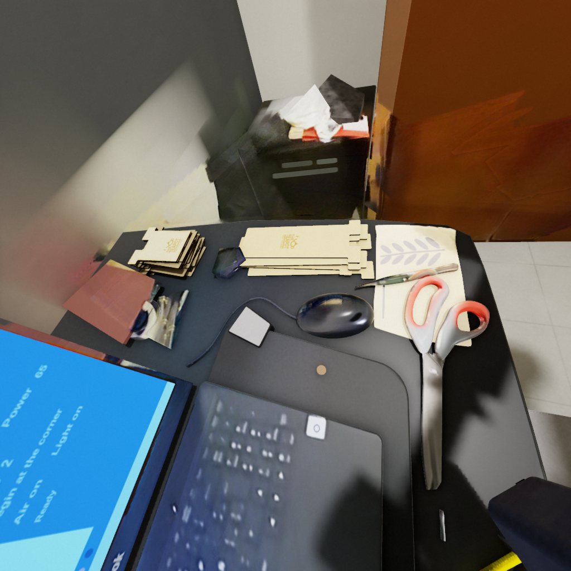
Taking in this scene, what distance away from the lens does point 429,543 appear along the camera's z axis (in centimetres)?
21.5

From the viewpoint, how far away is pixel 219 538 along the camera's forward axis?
22.5 cm

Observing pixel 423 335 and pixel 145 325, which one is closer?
pixel 423 335

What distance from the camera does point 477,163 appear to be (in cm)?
83.1

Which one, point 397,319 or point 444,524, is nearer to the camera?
point 444,524

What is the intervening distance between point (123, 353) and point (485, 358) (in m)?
0.535

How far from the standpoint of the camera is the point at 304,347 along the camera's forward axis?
0.311 metres

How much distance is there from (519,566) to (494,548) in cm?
1.6

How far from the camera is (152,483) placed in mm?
255

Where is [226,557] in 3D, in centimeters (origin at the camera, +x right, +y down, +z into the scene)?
(-5.6, 26.0, 21.7)

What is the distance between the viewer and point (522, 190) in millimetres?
893

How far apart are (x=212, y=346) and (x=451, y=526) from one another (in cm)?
33.8

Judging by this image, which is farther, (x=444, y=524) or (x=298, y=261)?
(x=298, y=261)

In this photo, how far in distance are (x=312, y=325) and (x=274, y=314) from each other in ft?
0.242

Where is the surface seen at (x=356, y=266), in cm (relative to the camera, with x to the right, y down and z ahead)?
(11.4, -3.0, 36.2)

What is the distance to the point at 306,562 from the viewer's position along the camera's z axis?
205mm

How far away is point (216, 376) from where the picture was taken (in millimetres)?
318
